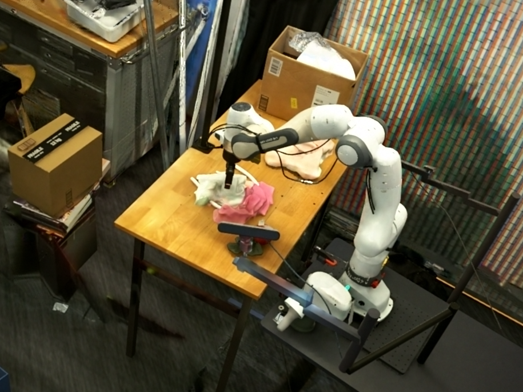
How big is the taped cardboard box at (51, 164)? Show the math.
True size ≈ 43.7 cm
Opposite edges: (15, 194), (96, 130)
Apparent size = √((96 − 15)² + (194 − 130)²) = 103 px
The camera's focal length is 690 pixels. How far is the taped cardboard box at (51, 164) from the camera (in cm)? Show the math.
Depth = focal length × true size ÷ apparent size = 690 × 43.7 ÷ 103 = 292.7 cm
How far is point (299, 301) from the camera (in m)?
1.920
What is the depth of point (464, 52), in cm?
300.4
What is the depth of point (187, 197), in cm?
262.6
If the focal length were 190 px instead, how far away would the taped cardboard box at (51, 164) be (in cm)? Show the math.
Depth = focal length × true size ÷ apparent size = 190 × 43.7 ÷ 103 = 80.6 cm
